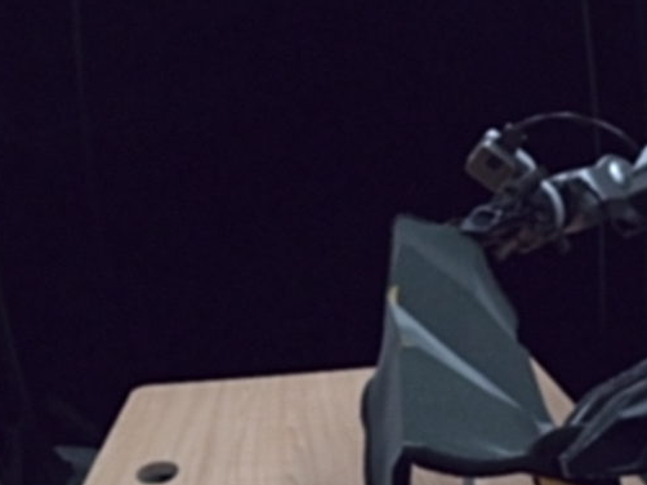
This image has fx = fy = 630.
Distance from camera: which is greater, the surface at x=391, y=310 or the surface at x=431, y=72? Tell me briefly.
That's the surface at x=431, y=72.
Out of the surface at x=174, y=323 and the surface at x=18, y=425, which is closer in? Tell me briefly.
It's the surface at x=18, y=425.
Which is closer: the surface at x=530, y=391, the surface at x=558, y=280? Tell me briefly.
That would be the surface at x=530, y=391.
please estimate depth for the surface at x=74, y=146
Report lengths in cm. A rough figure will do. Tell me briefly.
183 cm.
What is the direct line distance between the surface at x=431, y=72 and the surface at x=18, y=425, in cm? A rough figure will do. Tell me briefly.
Around 156 cm, point to point.
